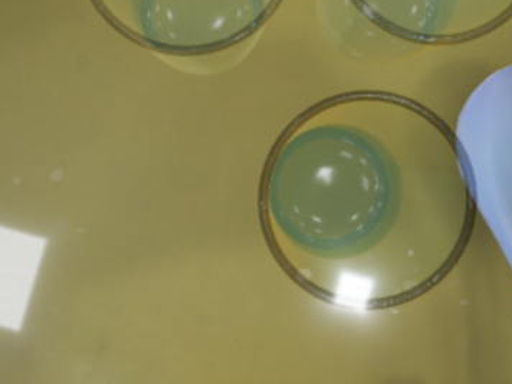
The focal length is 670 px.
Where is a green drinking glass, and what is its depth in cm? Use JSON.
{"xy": [340, 213], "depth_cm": 22.0}
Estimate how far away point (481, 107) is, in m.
0.224
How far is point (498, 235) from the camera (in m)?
0.215
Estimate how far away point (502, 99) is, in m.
0.226
